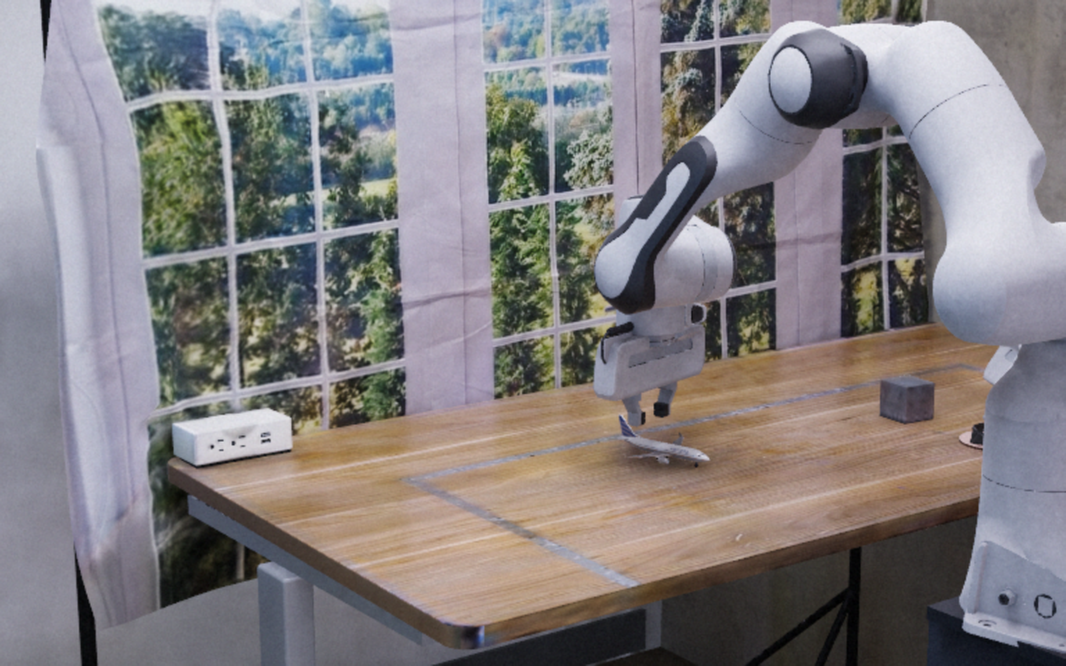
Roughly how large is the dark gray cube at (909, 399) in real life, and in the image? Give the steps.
True size ≈ 7.5 cm
Edges: (880, 399), (934, 399)
Size in the image = 934 - 880 = 54 px
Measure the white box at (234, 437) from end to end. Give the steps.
True size ≈ 15.4 cm
Edges: (173, 447), (291, 428)
Size in the image = sqrt((291 - 173)^2 + (447 - 428)^2) = 120 px
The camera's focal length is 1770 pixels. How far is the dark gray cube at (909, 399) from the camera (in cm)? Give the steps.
Depth = focal length * true size / size in the image = 1770 * 7.5 / 54 = 245.8 cm
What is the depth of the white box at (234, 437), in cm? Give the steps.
Depth = focal length * true size / size in the image = 1770 * 15.4 / 120 = 227.2 cm
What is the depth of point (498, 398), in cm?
262.6
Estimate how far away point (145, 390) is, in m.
2.264
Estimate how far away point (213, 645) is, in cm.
329.2
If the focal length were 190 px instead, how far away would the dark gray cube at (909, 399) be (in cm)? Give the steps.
Depth = focal length * true size / size in the image = 190 * 7.5 / 54 = 26.4 cm
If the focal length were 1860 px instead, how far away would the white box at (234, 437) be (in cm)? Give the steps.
Depth = focal length * true size / size in the image = 1860 * 15.4 / 120 = 238.7 cm
